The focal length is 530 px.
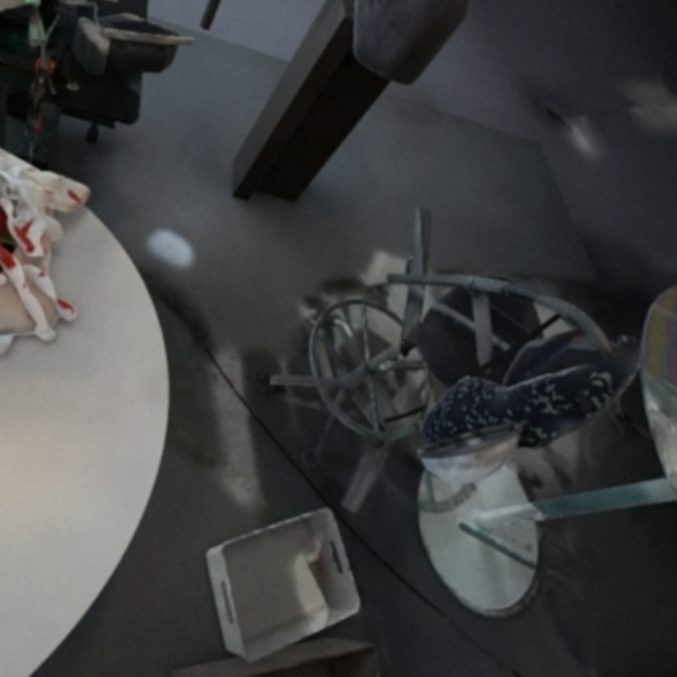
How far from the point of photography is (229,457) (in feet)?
5.826

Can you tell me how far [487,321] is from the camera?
1311mm

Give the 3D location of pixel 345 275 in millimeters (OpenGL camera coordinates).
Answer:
(24, 285, -2355)

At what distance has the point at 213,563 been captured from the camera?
1569 millimetres

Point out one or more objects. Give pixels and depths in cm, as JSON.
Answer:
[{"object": "white basket", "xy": [300, 598], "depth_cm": 173.4}, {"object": "dark grey equipment", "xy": [119, 36], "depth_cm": 98.1}, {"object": "dark rectangular furniture", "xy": [275, 152], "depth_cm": 196.2}]

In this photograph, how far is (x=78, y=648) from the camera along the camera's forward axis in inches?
54.43

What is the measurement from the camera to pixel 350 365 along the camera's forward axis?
7.163 feet

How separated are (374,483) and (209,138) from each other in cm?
158.1

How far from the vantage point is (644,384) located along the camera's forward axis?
1.231 m

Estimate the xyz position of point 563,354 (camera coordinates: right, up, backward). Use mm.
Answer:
(501, -29, -1269)

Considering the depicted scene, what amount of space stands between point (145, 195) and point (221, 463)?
1048mm

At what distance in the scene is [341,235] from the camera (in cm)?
243.8

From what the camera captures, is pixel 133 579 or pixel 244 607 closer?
pixel 133 579

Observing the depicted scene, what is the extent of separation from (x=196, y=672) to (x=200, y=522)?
0.377 m

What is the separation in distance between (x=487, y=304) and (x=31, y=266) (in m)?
0.967

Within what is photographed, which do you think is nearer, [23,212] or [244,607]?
[23,212]

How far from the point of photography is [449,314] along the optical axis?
59.45 inches
